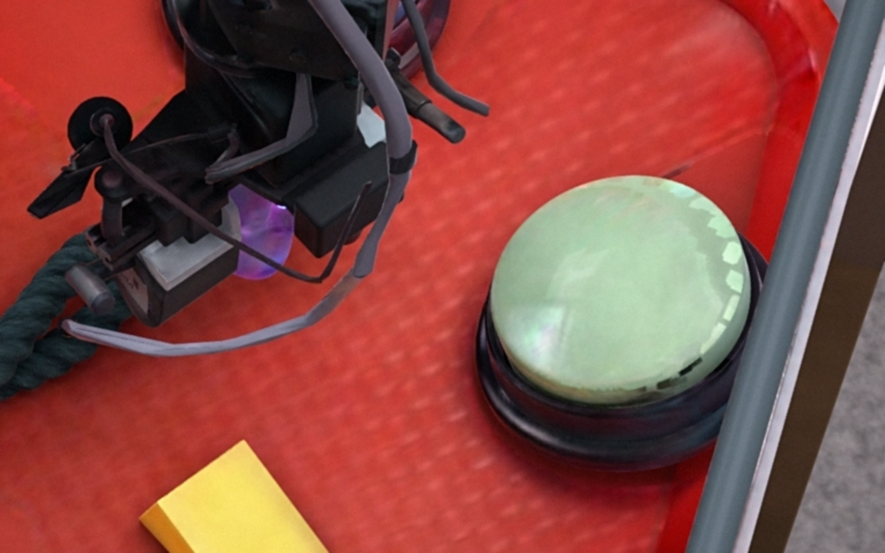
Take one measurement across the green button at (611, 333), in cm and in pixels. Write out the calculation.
Real span ≈ 8.6 cm
Edge pixels: (572, 466), (657, 177)
Apparent span = √((657 − 572)² + (466 − 177)²) = 301 px
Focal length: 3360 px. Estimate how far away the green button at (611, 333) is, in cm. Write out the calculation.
Depth = focal length × real span / apparent span = 3360 × 8.6 / 301 = 96.0 cm
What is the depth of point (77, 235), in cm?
96.8
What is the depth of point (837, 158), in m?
0.704
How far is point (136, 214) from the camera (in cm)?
89.4
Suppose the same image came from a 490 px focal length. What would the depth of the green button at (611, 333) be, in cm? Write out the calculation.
Depth = focal length × real span / apparent span = 490 × 8.6 / 301 = 14.0 cm
